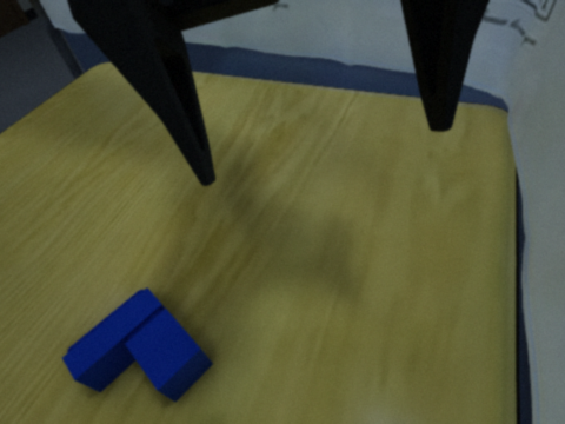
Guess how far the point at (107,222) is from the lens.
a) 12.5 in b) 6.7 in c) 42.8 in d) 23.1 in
a) 12.5 in
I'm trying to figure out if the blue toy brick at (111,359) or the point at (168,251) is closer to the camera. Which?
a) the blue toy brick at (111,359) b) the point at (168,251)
a) the blue toy brick at (111,359)
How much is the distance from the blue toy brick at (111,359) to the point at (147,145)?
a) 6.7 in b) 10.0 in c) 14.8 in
b) 10.0 in
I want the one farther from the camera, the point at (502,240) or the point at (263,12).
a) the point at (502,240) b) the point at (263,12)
b) the point at (263,12)
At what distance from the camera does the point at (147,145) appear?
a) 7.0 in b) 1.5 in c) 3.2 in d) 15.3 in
d) 15.3 in
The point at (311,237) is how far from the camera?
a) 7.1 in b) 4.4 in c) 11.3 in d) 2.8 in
c) 11.3 in
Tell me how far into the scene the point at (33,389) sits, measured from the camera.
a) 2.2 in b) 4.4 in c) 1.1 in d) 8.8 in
d) 8.8 in
